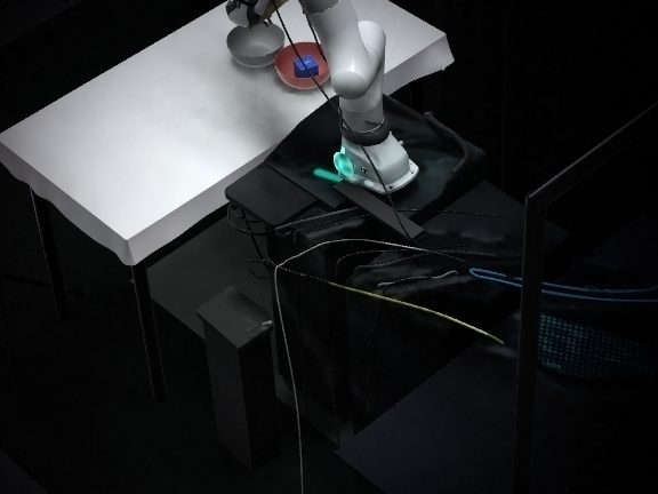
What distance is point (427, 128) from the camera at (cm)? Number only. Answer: 483
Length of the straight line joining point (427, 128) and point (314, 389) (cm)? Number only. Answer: 82
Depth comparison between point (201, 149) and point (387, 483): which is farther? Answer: point (201, 149)
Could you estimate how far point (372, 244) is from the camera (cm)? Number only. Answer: 472
